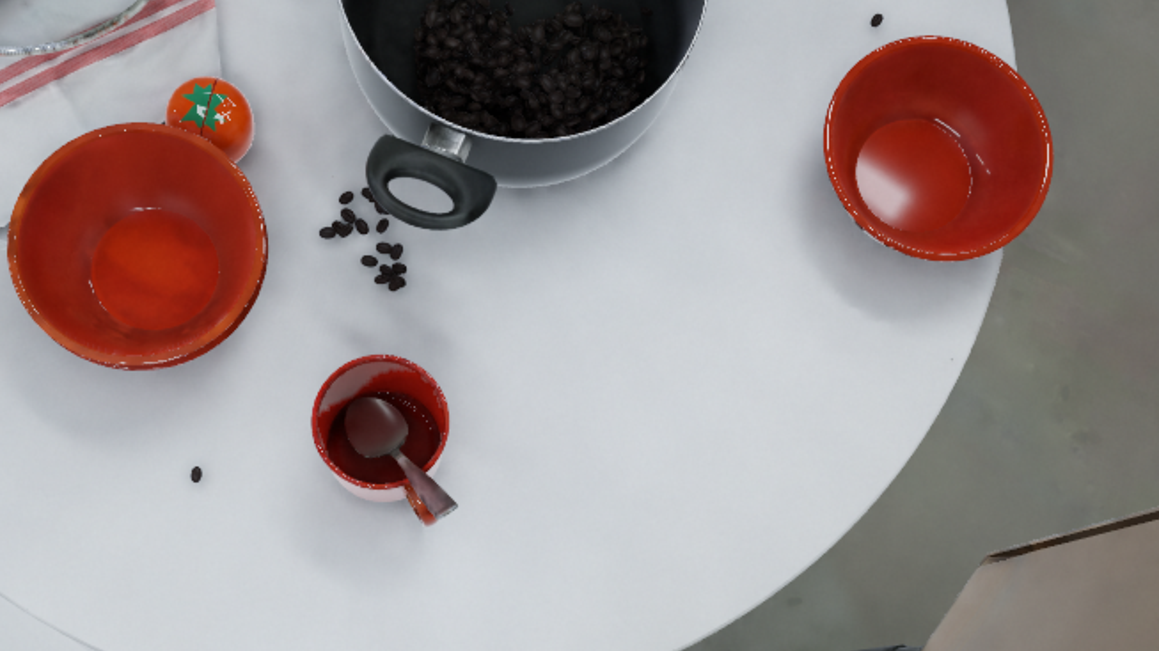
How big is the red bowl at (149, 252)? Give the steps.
Real size ≈ 16.3 cm
Edge pixels: (7, 243), (266, 243)
Size in the image = 266 - 7 = 259 px
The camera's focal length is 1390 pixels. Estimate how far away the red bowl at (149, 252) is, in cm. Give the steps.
Depth = focal length * real size / size in the image = 1390 * 16.3 / 259 = 87.5 cm
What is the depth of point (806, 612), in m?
1.717
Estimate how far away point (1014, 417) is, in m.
1.777
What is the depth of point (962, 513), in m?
1.754
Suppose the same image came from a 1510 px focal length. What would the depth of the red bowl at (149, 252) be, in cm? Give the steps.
Depth = focal length * real size / size in the image = 1510 * 16.3 / 259 = 95.0 cm
